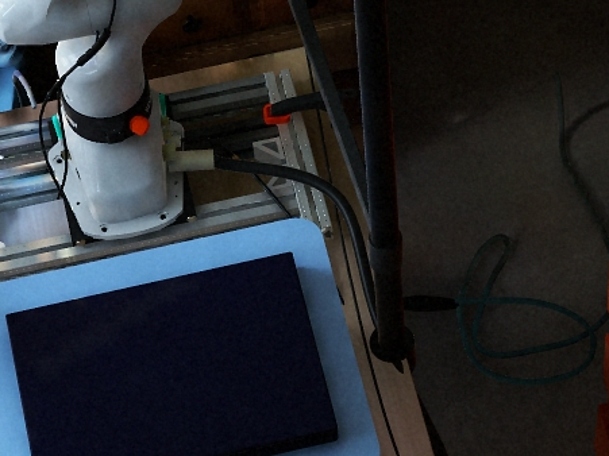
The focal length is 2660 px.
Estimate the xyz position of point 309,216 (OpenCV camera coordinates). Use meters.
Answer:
(0.007, -0.015, 3.573)

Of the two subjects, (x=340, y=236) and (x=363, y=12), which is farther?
(x=340, y=236)

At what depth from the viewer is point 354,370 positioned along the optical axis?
3.22 meters

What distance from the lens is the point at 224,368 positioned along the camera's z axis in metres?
3.19

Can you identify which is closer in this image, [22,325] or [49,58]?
[22,325]

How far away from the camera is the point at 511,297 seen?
4365mm

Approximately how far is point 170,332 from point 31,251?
41.6cm

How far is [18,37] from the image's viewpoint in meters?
3.34

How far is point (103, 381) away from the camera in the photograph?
10.488 feet

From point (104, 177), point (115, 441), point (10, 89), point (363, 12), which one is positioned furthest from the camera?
point (10, 89)

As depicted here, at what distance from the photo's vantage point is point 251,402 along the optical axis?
3166 mm

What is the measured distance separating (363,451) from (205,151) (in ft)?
1.96

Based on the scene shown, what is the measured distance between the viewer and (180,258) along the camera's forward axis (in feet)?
10.92

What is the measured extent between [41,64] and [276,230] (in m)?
0.68

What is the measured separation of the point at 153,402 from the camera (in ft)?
10.42

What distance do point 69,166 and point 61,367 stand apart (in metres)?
0.48

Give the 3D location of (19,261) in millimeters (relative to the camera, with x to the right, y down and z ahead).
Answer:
(-380, 44, 3562)
